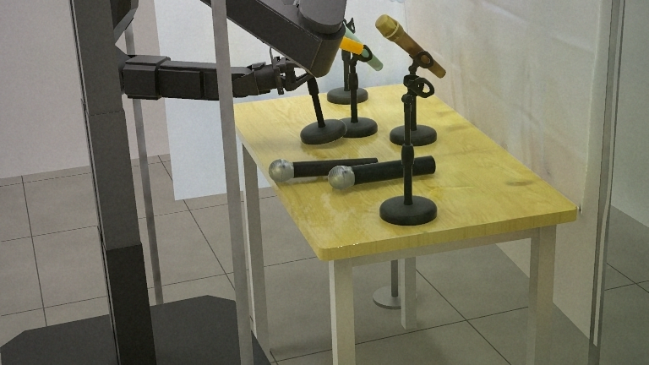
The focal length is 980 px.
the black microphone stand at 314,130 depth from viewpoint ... 2.3 m
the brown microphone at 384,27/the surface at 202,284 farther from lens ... The surface at 202,284
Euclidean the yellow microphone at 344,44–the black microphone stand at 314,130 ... 0.2 m
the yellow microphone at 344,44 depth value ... 2.2 m
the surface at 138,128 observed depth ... 2.6 m
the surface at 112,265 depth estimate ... 2.1 m
